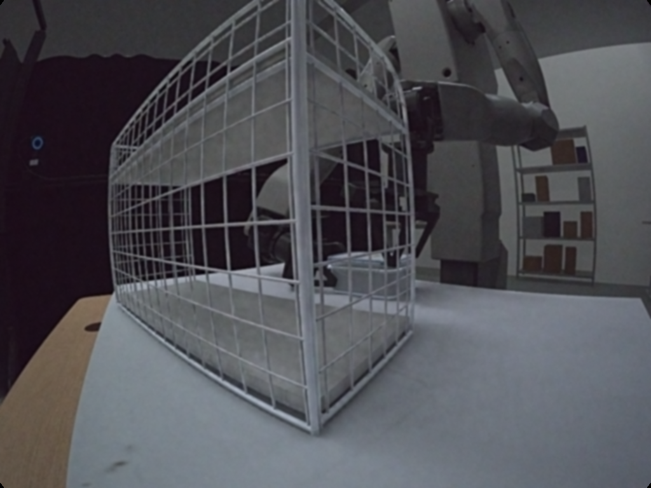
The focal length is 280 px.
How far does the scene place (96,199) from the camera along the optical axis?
36.56 inches

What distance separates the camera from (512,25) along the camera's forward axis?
462 mm

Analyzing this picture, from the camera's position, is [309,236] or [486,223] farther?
[486,223]

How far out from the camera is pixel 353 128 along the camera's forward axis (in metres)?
0.232

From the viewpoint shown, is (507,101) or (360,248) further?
(360,248)

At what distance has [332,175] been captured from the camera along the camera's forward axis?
5.550 feet

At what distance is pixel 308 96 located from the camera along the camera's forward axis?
0.165 m

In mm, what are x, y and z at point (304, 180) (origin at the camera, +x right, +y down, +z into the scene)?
(-9, -27, 114)

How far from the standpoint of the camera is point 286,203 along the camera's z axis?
54.9cm

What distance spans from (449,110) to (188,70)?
4.595ft

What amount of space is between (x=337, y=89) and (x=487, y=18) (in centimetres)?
78.4

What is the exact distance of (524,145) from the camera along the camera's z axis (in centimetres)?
52.3

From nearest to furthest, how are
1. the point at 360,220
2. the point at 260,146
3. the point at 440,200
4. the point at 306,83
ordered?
the point at 306,83
the point at 260,146
the point at 440,200
the point at 360,220

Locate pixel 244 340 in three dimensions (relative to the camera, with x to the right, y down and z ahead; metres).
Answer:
(-0.065, 0.078, 0.209)

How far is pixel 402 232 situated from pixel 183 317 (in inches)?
10.52

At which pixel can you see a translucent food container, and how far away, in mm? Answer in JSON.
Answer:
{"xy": [341, 283], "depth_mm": 414}

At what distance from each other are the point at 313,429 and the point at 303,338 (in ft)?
0.172

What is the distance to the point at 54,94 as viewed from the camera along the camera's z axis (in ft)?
2.344
